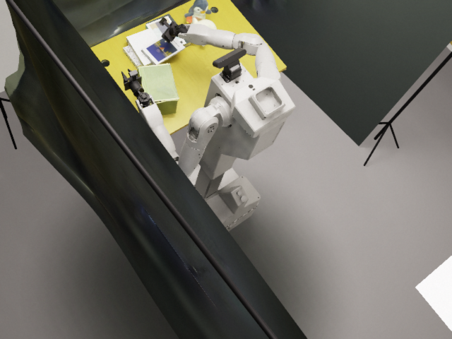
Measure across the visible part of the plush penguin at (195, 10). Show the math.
Physical size: about 16.9 cm
Edge pixels: (184, 15), (208, 6)
Size in pixels = sqrt((208 - 184)^2 + (15 - 6)^2) = 26 px
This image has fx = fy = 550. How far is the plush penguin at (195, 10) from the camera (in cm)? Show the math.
Distance from the camera = focal length * physical size / size in pixels = 550 * 16.9 / 26 = 357.5 cm
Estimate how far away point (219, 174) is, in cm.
341.8
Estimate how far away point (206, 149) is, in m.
3.207
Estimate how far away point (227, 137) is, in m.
2.888
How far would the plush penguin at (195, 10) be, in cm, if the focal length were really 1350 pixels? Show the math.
Distance from the camera = focal length * physical size / size in pixels = 1350 * 16.9 / 26 = 877.5 cm
